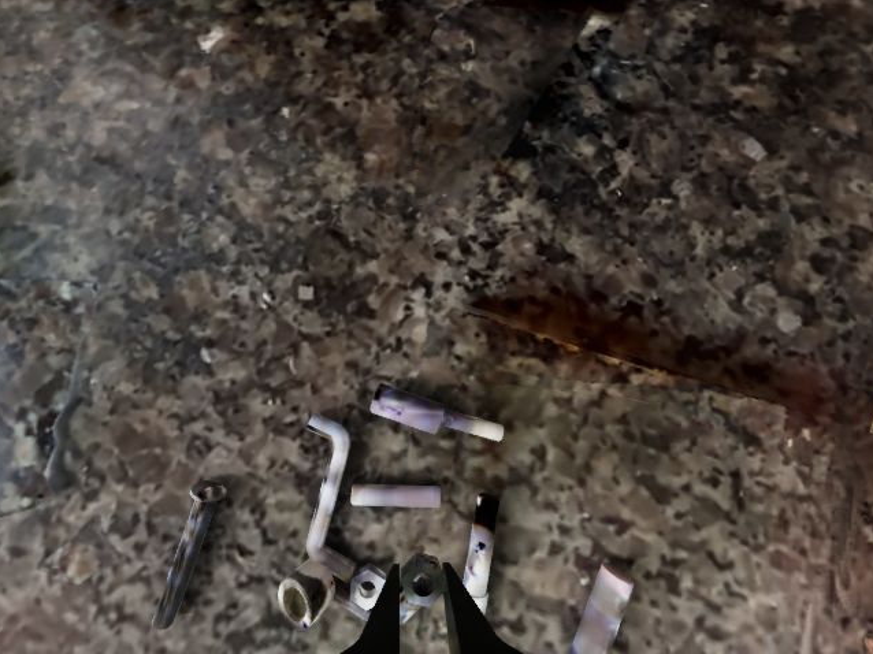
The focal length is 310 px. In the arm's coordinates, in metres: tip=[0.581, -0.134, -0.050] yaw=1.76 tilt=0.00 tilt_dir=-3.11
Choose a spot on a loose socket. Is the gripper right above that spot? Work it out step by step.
Loose socket: pixel (294, 605)
Going straight down, the gripper lands at: (418, 510)
Gap right in the image ≈ -0.042 m
Gap up in the image ≈ -0.027 m
Image right, in the arm's axes = (cos(yaw), sin(yaw)) = (cos(1.76), sin(1.76)) = (-0.188, 0.982)
Image up, in the arm's axes = (-sin(yaw), cos(yaw)) = (-0.982, -0.188)
Move = gap right * image right + gap up * image up = -0.042 * (-0.188, 0.982) + (-0.027) * (-0.982, -0.188) = (0.034, -0.036) m
Target = tip + move = (0.581, -0.134) + (0.034, -0.036) = (0.615, -0.170) m
Distance to move = sqrt(0.034^2 + (-0.036)^2) = 0.050 m
Lined up (within 0.02 m)? 0.050 >= 0.02, so no
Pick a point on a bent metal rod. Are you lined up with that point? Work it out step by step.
Bent metal rod: pixel (315, 547)
Going straight down, the gripper lands at: (418, 510)
Gap right in the image ≈ -0.037 m
Gap up in the image ≈ -0.010 m
Image right, in the arm's axes = (cos(yaw), sin(yaw)) = (cos(1.76), sin(1.76)) = (-0.188, 0.982)
Image up, in the arm's axes = (-sin(yaw), cos(yaw)) = (-0.982, -0.188)
Move = gap right * image right + gap up * image up = -0.037 * (-0.188, 0.982) + (-0.010) * (-0.982, -0.188) = (0.017, -0.034) m
Target = tip + move = (0.581, -0.134) + (0.017, -0.034) = (0.598, -0.168) m
Distance to move = sqrt(0.017^2 + (-0.034)^2) = 0.038 m
Lined up (within 0.02 m)? 0.038 >= 0.02, so no
